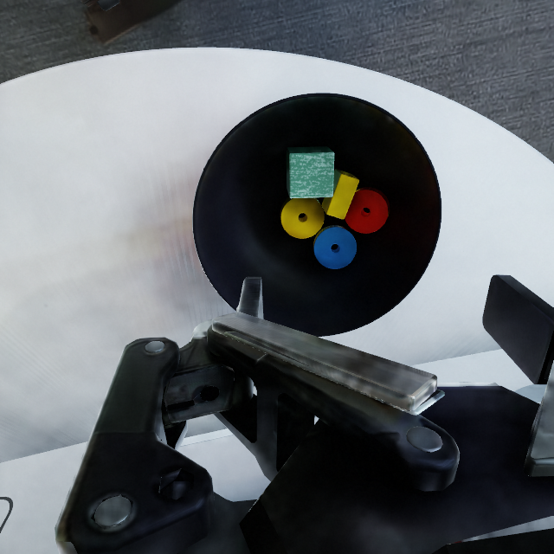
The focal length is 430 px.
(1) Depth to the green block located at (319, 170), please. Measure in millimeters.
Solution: 310 millimeters
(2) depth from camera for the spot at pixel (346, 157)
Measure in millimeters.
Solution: 340 millimeters
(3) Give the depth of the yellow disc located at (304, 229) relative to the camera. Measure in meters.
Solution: 0.347 meters
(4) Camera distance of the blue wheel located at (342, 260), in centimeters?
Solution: 35.4 centimeters
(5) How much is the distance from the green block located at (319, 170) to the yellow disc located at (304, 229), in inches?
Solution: 2.1 inches
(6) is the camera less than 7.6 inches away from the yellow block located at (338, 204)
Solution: no
